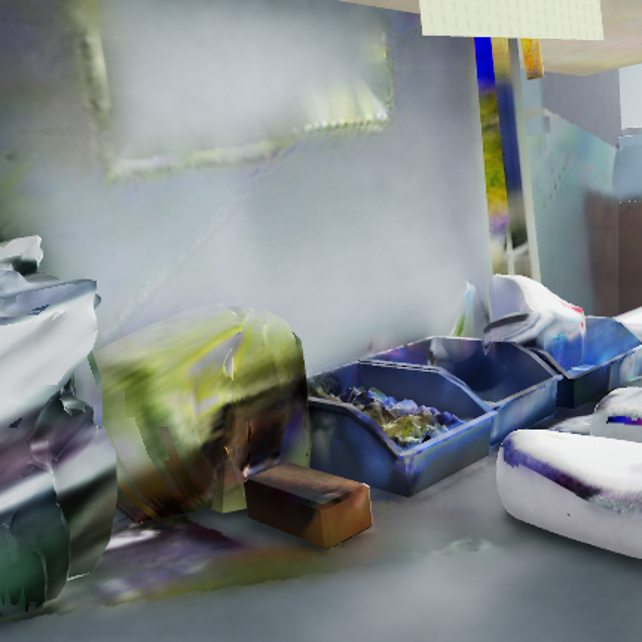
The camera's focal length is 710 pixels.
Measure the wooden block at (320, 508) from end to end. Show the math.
True span ≈ 11.0 cm
Endpoints: (243, 486), (372, 524)
Span in pixels = sqrt((372 - 243)^2 + (524 - 486)^2) = 134 px
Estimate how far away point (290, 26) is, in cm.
70.8
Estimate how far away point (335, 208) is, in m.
0.760
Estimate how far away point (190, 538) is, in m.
0.555
